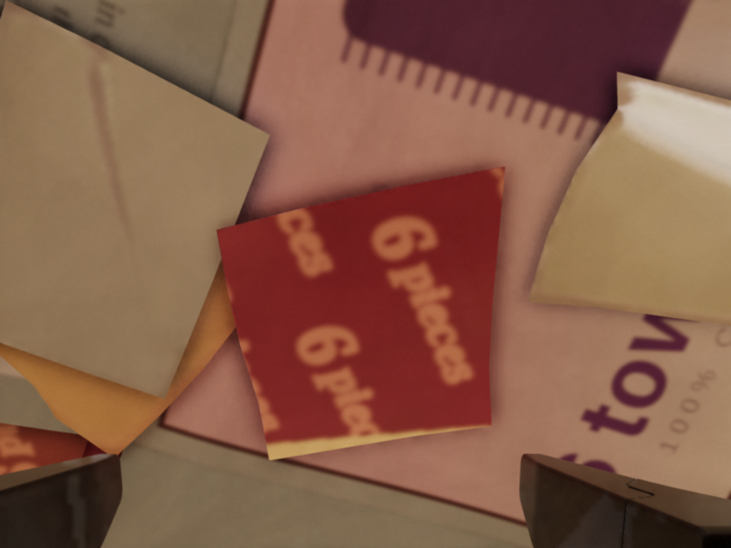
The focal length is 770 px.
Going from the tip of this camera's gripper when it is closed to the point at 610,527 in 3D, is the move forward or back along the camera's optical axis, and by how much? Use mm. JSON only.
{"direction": "back", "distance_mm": 49}

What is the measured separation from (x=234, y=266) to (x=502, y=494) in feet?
0.385

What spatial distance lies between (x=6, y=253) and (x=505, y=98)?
142mm

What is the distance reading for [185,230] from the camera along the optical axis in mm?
212

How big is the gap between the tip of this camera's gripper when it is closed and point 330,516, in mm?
93

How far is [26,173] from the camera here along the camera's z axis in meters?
0.204

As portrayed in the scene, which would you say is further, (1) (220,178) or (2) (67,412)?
(2) (67,412)

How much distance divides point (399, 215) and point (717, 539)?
0.437ft

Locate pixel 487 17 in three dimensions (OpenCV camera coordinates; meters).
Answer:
(0.031, -0.065, 0.196)

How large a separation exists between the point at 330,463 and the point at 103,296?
0.088 metres

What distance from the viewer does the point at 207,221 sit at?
21.2 cm

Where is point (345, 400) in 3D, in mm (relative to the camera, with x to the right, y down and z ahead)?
(-6, 39, 234)

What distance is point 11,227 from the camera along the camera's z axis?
0.684 feet

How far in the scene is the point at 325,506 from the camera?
0.828 ft

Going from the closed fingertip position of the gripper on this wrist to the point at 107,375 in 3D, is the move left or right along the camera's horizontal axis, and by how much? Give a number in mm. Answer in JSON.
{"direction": "left", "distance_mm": 66}

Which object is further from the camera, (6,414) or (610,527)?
(6,414)

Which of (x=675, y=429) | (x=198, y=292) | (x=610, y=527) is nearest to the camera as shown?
(x=610, y=527)

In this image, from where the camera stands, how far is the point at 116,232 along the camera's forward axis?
0.693 ft

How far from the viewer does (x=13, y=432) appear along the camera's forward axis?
0.821 feet

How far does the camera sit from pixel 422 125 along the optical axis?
207 millimetres

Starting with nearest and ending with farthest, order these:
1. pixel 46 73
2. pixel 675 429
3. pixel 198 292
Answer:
pixel 46 73
pixel 198 292
pixel 675 429

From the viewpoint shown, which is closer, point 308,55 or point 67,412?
point 308,55

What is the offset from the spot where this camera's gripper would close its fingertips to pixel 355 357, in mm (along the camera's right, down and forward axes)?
(7, -18, 61)

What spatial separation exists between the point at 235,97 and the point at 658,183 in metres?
0.118

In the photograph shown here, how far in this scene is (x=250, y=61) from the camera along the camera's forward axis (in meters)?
0.202

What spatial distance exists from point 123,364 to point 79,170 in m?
0.058

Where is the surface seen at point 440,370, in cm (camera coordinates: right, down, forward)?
(2.2, 2.9, 23.2)
